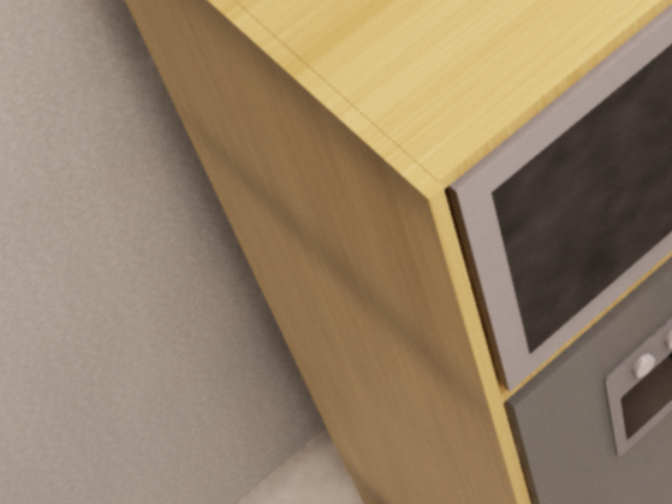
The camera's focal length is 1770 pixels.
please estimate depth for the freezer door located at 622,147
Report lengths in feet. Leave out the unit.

3.7

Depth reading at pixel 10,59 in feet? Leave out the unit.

4.6

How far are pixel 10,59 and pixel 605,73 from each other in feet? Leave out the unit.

1.8

